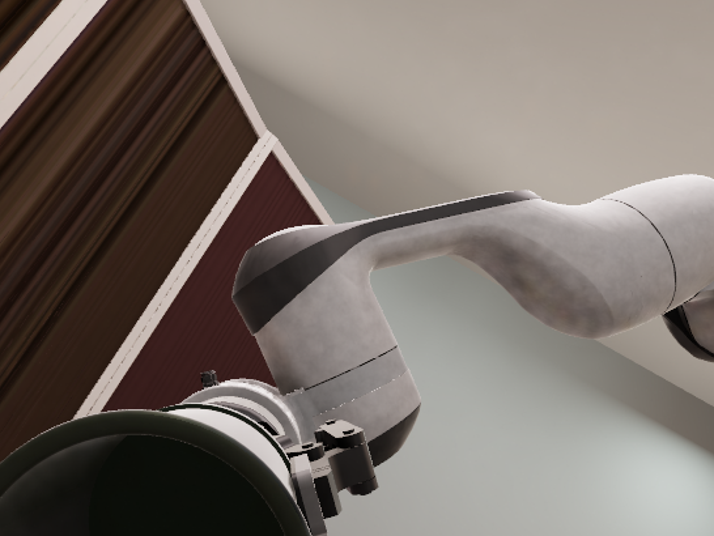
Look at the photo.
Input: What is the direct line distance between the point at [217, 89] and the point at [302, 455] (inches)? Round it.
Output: Roughly 46 inches.
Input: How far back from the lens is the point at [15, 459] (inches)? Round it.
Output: Looks like 5 inches.
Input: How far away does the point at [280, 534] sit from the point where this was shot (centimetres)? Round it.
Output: The point at [280, 534] sits about 23 centimetres away.
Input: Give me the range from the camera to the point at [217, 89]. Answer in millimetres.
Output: That's 1291 millimetres.
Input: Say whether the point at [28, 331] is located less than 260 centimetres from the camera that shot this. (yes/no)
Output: yes
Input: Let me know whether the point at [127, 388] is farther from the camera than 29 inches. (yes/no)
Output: yes
